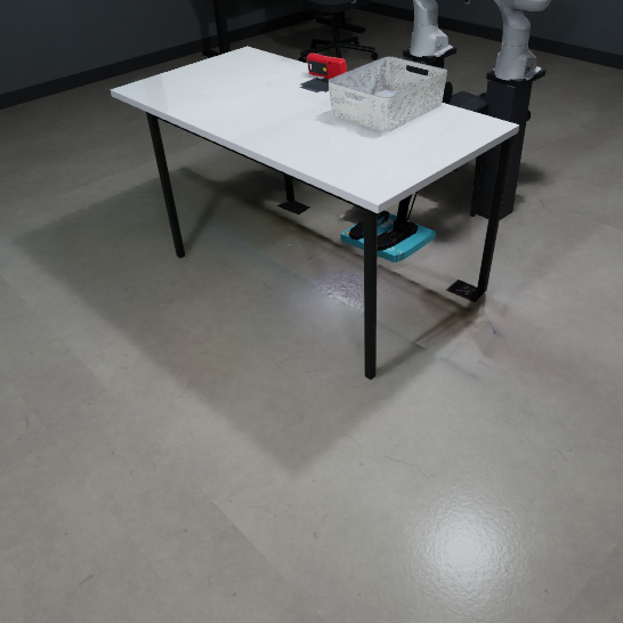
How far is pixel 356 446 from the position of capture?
2.189 m

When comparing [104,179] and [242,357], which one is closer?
[242,357]

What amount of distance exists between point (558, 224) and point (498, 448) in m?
1.494

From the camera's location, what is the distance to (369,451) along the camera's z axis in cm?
217.1

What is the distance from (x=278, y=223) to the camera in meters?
3.343

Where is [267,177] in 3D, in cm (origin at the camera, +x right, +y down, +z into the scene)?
(-25.0, -76.5, 374.6)

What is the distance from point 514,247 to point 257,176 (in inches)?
59.73

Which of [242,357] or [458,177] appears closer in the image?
[242,357]

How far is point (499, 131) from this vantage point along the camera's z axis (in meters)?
2.281

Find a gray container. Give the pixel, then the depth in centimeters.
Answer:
[374, 105], 228.1 centimeters

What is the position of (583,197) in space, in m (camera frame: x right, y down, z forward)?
(1.414, -0.590, 3.384)

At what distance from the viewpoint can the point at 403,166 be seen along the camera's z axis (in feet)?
6.927

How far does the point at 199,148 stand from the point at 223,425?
2.318 metres

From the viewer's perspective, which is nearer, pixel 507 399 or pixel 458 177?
pixel 507 399

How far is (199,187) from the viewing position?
3690mm

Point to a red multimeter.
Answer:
[339, 67]

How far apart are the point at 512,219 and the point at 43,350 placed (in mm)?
2242

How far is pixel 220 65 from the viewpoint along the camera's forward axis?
2.993 m

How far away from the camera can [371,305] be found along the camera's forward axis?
2202mm
